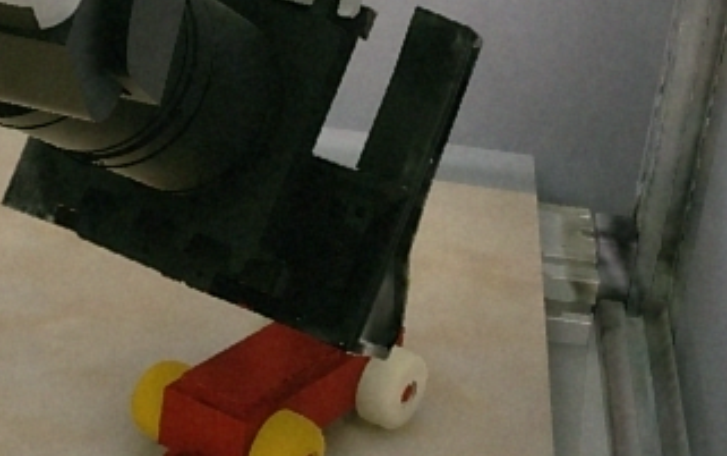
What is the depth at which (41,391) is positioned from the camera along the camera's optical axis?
94.8cm

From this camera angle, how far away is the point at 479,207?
1131 millimetres

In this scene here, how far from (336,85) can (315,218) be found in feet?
0.13

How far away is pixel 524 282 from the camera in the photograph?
3.527 feet

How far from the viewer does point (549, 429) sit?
0.97m

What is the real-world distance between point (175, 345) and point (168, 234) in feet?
0.56

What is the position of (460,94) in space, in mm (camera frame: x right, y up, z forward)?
(29, 39, 825)

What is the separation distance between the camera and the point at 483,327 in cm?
103.6

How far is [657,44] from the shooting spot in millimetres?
1165

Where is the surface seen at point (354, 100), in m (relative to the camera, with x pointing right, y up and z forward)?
(-0.004, 0.054, 1.179)

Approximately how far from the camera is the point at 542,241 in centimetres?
114.8

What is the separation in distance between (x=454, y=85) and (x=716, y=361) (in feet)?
0.96

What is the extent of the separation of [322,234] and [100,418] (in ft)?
0.51

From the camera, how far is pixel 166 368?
0.92 metres
